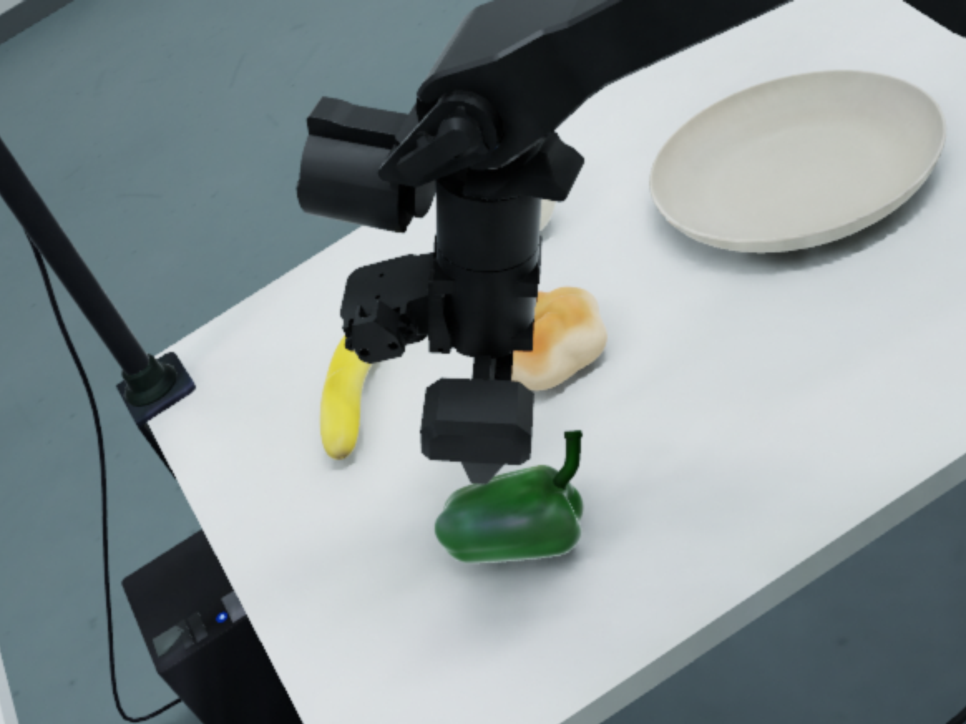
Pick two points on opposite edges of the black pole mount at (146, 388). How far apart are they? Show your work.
Physical size ≈ 6.6 cm
Edge pixels: (124, 402), (183, 365)
Apparent size = √((183 − 124)² + (402 − 365)²) = 70 px
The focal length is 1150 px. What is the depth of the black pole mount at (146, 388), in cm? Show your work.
Distance from the camera = focal length × physical size ÷ apparent size = 1150 × 6.6 ÷ 70 = 108.4 cm
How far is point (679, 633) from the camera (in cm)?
70.4
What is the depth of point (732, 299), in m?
0.880
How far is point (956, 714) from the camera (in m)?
1.354
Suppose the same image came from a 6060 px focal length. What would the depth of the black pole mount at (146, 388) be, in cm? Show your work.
Distance from the camera = focal length × physical size ÷ apparent size = 6060 × 6.6 ÷ 70 = 571.4 cm
